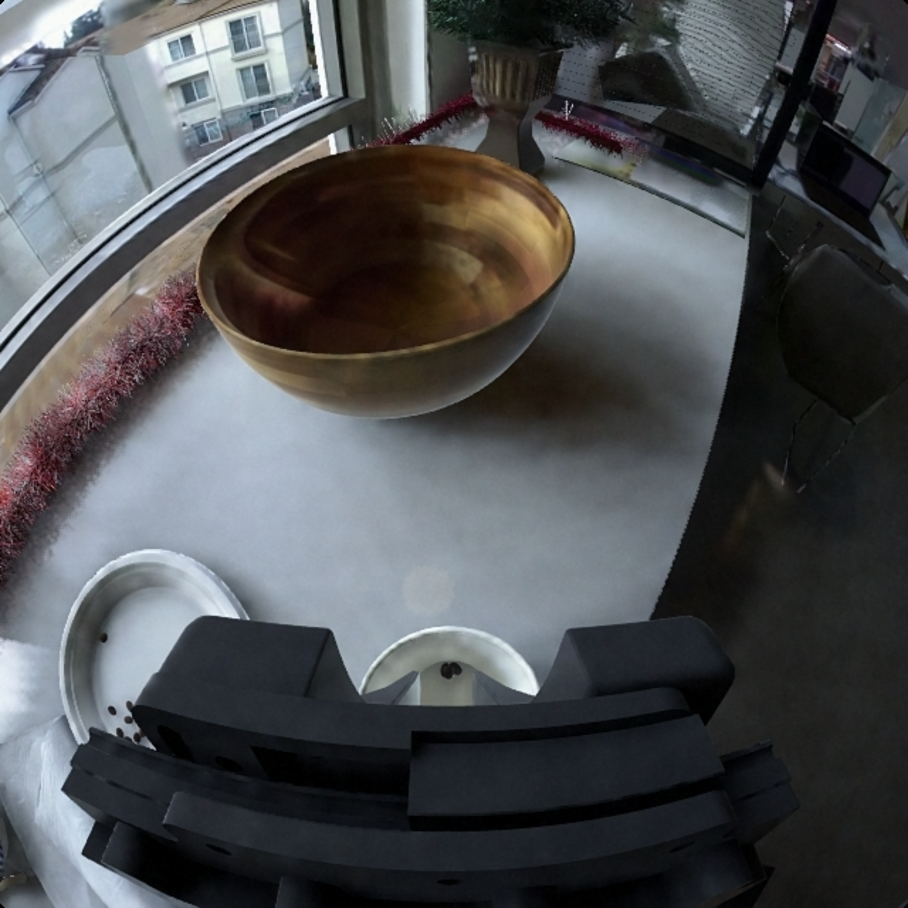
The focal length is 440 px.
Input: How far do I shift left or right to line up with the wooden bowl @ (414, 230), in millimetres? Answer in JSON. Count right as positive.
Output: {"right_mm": -35}
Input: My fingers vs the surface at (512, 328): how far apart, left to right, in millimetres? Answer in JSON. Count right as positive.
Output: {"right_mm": 41}
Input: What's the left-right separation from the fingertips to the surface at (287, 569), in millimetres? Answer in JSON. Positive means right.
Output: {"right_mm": -127}
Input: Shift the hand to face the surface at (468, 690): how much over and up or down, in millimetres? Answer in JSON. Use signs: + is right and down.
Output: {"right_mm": 15, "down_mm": 127}
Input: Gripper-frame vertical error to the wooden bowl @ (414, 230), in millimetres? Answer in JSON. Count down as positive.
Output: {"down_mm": -196}
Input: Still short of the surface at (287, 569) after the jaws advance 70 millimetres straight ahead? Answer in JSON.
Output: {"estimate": true}
